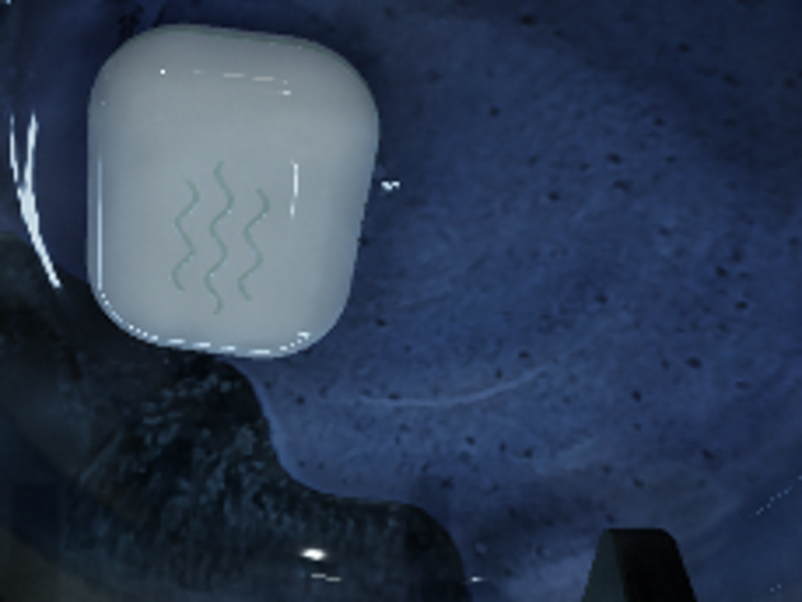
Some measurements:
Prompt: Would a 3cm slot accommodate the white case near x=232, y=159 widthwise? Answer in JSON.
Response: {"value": false}

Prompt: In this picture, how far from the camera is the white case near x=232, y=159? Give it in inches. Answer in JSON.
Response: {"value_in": 7.8}

